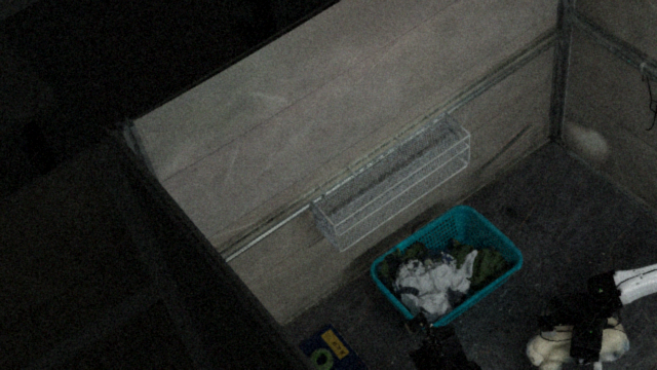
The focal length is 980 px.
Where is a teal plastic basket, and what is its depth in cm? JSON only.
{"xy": [462, 219], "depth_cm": 273.9}
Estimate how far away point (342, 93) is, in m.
2.260
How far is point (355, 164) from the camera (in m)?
2.452
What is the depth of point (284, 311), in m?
2.688
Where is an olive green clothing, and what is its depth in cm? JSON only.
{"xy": [388, 276], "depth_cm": 263.8}
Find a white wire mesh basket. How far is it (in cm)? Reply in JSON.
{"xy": [322, 215], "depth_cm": 237.2}
